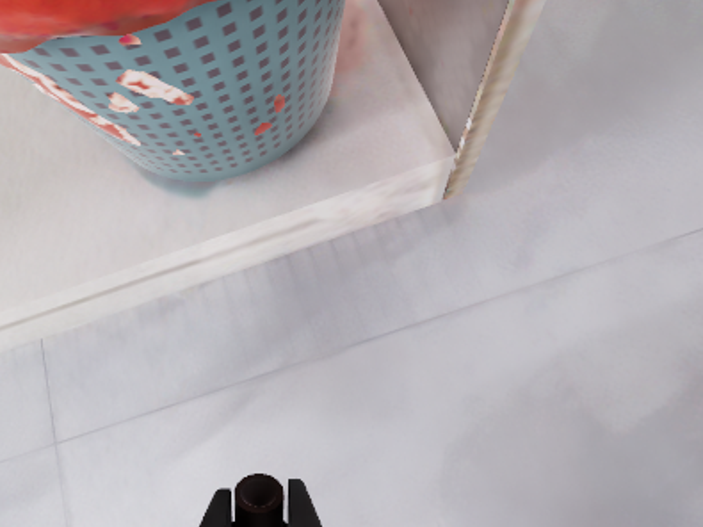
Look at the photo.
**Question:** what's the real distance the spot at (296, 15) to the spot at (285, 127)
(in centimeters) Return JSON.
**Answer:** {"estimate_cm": 10.6}

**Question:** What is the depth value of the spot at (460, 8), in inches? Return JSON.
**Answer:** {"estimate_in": 12.2}

